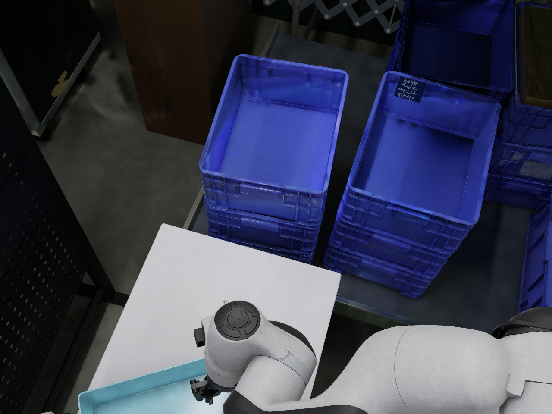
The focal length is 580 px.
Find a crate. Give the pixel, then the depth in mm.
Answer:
[274, 157], 1610 mm

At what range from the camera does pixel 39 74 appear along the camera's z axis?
230.2cm

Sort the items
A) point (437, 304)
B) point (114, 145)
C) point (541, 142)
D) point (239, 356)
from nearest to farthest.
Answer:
1. point (239, 356)
2. point (541, 142)
3. point (437, 304)
4. point (114, 145)

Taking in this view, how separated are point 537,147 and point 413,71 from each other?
0.434m

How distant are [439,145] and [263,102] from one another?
52.9 centimetres

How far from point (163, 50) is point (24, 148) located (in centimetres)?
92.9

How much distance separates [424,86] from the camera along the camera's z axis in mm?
1575

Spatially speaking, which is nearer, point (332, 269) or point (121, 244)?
point (332, 269)

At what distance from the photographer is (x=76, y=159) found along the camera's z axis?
8.359ft

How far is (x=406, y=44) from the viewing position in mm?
1862

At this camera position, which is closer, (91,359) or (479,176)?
(479,176)

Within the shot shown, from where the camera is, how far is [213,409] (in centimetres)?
132.2

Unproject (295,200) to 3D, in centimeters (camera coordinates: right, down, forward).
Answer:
(4.7, -1.6, 141.2)

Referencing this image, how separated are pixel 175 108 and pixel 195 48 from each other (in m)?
0.404

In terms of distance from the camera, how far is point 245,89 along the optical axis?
1.691 meters

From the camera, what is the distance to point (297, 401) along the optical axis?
78.2cm

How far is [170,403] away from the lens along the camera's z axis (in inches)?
52.14

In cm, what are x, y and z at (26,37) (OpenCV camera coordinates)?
(-93.4, -63.4, 215.4)
